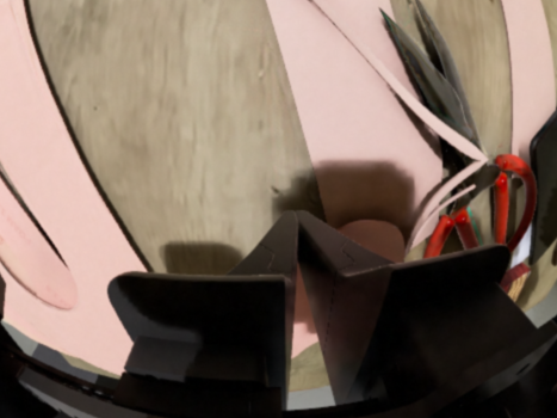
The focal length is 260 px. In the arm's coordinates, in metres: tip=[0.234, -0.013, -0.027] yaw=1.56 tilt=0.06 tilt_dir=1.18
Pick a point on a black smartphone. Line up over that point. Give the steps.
Black smartphone: at (555, 168)
Where the gripper would land: (288, 203)
Gap right in the picture: about 0.225 m
Gap up in the picture: about 0.007 m
Picture right, in the arm's axes = (cos(yaw), sin(yaw)) = (cos(1.56), sin(1.56)) = (0.011, 1.000)
Picture up, in the arm's axes = (-sin(yaw), cos(yaw)) = (-1.000, 0.011)
Move = gap right * picture right + gap up * picture up = 0.225 * (0.011, 1.000) + 0.007 * (-1.000, 0.011) = (-0.005, 0.225) m
New position = tip + move = (0.234, -0.013) + (-0.005, 0.225) = (0.229, 0.212) m
Distance to move = sqrt((-0.005)^2 + 0.225^2) = 0.225 m
Lined up already (within 0.02 m)? 0.225 >= 0.02, so no
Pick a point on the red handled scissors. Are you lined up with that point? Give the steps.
Red handled scissors: at (478, 177)
Where the gripper would land: (288, 203)
Gap right in the picture: about 0.110 m
Gap up in the picture: about 0.009 m
Picture right, in the arm's axes = (cos(yaw), sin(yaw)) = (cos(1.56), sin(1.56)) = (0.011, 1.000)
Picture up, in the arm's axes = (-sin(yaw), cos(yaw)) = (-1.000, 0.011)
Move = gap right * picture right + gap up * picture up = 0.110 * (0.011, 1.000) + 0.009 * (-1.000, 0.011) = (-0.008, 0.110) m
New position = tip + move = (0.234, -0.013) + (-0.008, 0.110) = (0.226, 0.097) m
Distance to move = sqrt((-0.008)^2 + 0.110^2) = 0.110 m
Lined up (within 0.02 m)? 0.110 >= 0.02, so no
